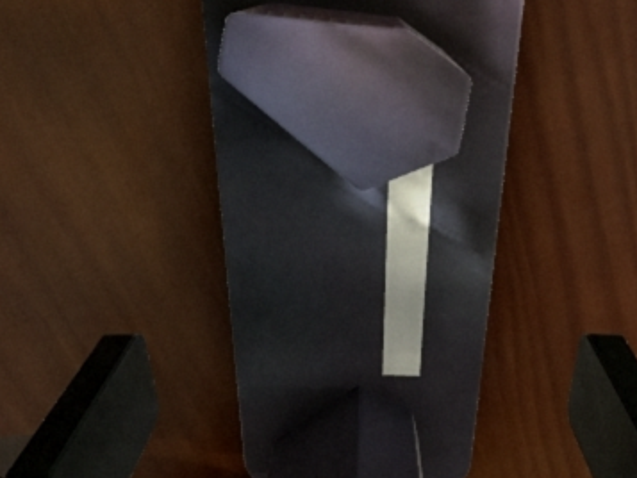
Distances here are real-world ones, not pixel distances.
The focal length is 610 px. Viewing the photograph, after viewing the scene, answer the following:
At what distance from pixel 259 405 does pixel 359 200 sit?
61 millimetres

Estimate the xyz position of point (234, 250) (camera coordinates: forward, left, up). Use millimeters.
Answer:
(138, 18, -2)

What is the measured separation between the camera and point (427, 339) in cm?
14.4

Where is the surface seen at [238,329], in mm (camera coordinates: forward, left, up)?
(147, 18, -21)

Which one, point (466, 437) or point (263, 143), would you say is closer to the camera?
point (263, 143)

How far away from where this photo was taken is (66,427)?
97mm

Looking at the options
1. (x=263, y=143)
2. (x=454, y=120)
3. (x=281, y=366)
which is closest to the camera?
(x=454, y=120)

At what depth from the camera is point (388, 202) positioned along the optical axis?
0.130m

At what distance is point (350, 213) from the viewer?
0.132 meters

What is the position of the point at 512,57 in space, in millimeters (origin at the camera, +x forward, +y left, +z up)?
(115, -38, 36)

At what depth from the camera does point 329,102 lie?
88 millimetres

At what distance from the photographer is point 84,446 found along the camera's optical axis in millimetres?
98

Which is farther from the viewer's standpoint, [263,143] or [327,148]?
[263,143]

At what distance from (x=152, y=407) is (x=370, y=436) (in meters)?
0.047

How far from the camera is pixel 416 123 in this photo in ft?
0.288

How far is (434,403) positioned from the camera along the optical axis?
0.152m

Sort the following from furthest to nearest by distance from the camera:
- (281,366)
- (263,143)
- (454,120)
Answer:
(281,366) → (263,143) → (454,120)

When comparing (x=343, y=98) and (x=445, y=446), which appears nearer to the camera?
(x=343, y=98)

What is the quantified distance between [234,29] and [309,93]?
1.3cm

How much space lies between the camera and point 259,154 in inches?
5.03
